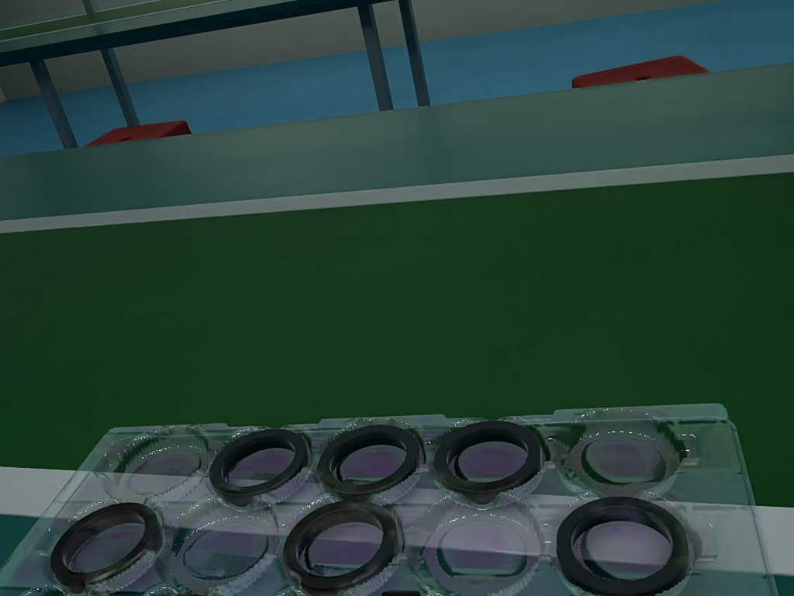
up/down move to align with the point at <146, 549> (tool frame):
Down 13 centimetres
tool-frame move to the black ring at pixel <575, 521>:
Right 6 centimetres, down 9 centimetres and forward 18 centimetres
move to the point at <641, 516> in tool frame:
Right 9 centimetres, down 9 centimetres and forward 18 centimetres
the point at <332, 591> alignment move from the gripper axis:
Left 5 centimetres and down 12 centimetres
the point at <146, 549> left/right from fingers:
Left 15 centimetres
